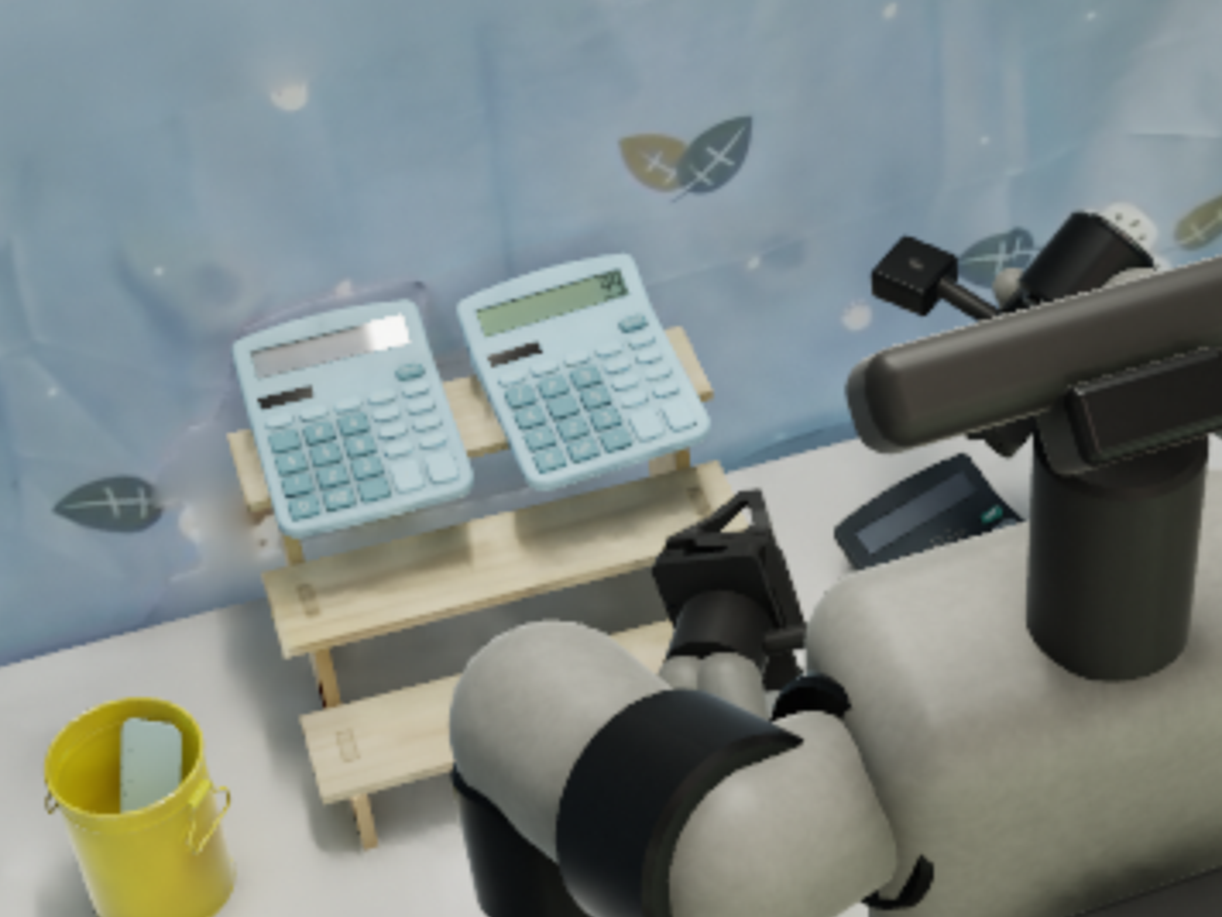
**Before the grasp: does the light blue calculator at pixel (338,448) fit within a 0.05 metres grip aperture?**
no

